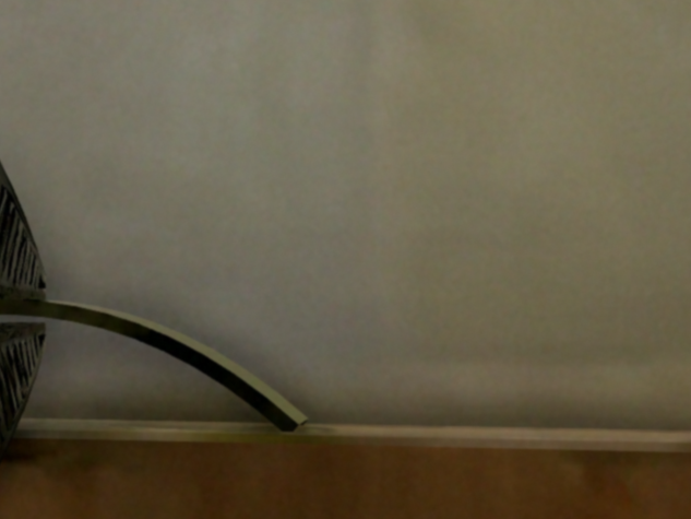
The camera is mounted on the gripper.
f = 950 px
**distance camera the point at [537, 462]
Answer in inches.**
6.4 in

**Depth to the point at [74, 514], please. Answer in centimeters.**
17.5 cm

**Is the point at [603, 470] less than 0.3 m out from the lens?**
yes

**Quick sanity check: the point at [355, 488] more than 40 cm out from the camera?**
no

